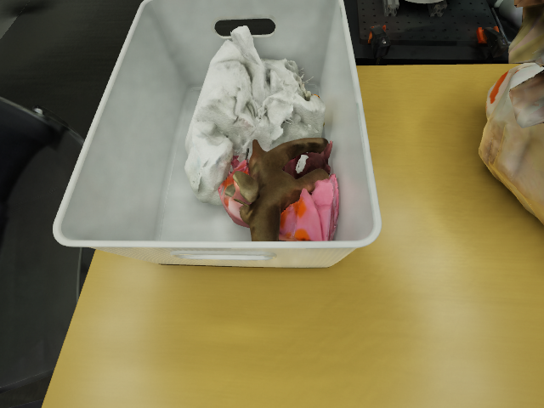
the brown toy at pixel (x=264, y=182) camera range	33.2 cm
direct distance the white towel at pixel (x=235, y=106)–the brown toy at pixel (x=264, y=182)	12.2 cm
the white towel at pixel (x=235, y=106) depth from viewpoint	36.2 cm
